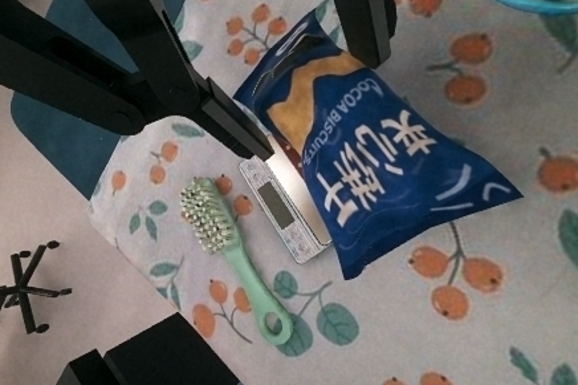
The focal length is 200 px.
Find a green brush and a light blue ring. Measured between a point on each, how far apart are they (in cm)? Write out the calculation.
Green brush: at (216, 229), depth ~ 16.7 cm
Light blue ring: at (524, 3), depth ~ 12.8 cm
Gap across the image ~ 26.5 cm
Depth gap = 16.7 - 12.8 = 3.9 cm
Total distance = sqrt(gap across the image**2 + depth gap**2) = sqrt(26.5**2 + 3.9**2) = 26.8 cm
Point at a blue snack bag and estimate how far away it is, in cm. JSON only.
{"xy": [406, 178], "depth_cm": 7.2}
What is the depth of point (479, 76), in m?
0.137
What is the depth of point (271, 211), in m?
0.166
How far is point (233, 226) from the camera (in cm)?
18.0
